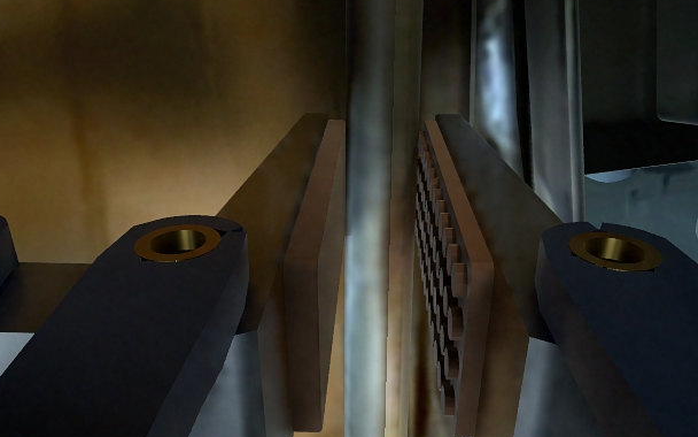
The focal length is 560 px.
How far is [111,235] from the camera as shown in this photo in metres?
0.15

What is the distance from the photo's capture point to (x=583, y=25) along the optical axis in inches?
6.99

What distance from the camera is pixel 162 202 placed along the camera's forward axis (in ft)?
0.47

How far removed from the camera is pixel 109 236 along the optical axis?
0.15 meters

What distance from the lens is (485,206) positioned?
5.8cm

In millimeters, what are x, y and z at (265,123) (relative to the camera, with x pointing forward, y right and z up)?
(139, -21, 23)

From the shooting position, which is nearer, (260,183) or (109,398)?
(109,398)

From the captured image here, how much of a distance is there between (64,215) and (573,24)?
0.425ft

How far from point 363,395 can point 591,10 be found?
0.14 m

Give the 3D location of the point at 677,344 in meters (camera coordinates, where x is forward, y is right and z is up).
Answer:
(0.029, 0.017, -0.007)

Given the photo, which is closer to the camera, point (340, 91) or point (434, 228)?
point (434, 228)

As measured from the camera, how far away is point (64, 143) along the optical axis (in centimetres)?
14.2

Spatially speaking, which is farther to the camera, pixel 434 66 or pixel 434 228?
pixel 434 66

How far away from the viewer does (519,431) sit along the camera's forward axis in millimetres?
40

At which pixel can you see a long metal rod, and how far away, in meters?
(384,397), 0.103 meters

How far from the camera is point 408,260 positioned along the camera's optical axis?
9.9 cm

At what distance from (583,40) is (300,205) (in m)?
0.15
